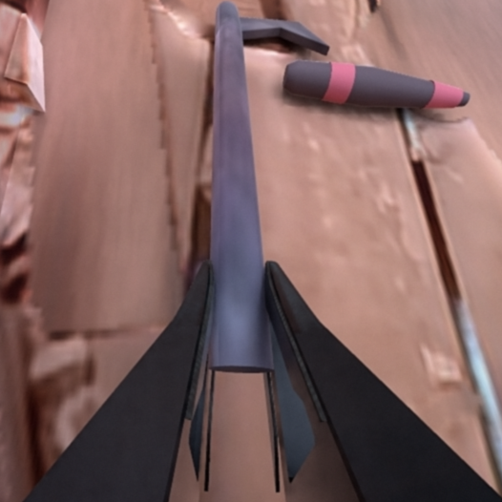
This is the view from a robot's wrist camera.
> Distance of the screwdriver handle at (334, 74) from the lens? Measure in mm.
208 millimeters.
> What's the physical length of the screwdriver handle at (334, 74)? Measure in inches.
5.5 inches.
